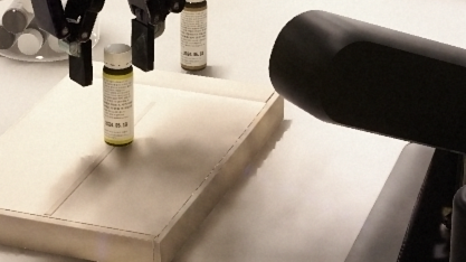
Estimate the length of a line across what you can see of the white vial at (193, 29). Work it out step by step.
Actual size ~ 6.3 cm
Endpoints: (193, 2), (193, 71)
Size in the image = 71 - 2 = 69 px
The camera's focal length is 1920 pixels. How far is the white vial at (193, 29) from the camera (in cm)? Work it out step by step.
Depth = focal length * actual size / size in the image = 1920 * 6.3 / 69 = 175.3 cm
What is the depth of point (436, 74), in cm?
57.8
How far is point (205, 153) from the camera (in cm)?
144.8
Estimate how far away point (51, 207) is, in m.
1.366
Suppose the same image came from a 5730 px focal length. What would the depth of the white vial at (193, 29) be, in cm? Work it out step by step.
Depth = focal length * actual size / size in the image = 5730 * 6.3 / 69 = 523.2 cm
